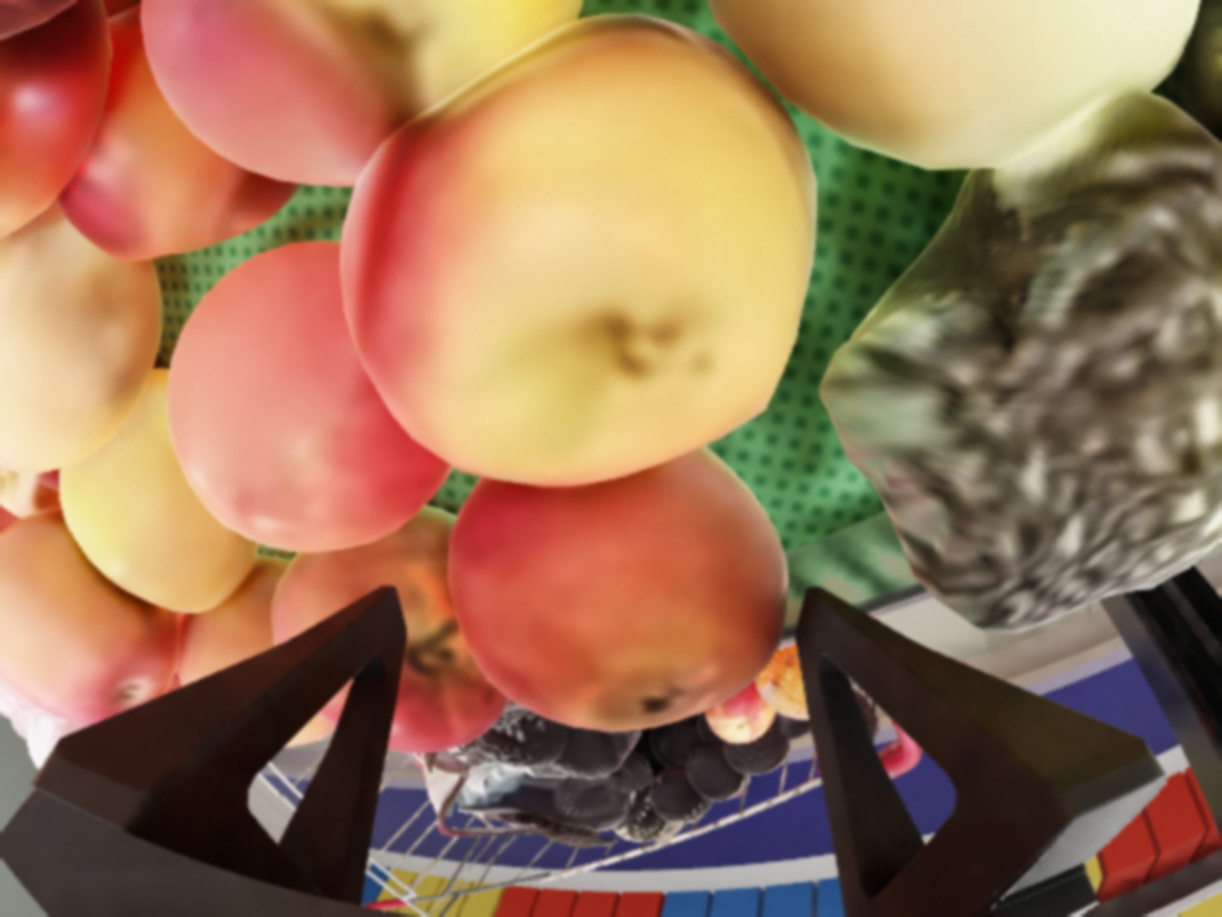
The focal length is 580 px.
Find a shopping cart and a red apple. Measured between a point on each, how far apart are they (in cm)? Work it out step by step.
Shopping cart: pixel (812, 782), depth ~ 51.2 cm
Red apple: pixel (680, 575), depth ~ 9.7 cm
Offset across the image ~ 36.9 cm
Depth offset = 51.2 - 9.7 = 41.5 cm
Total distance = sqrt(offset across the image**2 + depth offset**2) = sqrt(36.9**2 + 41.5**2) = 55.5 cm
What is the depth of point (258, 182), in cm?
9.9
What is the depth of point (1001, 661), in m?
1.10
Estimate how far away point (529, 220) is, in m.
0.06
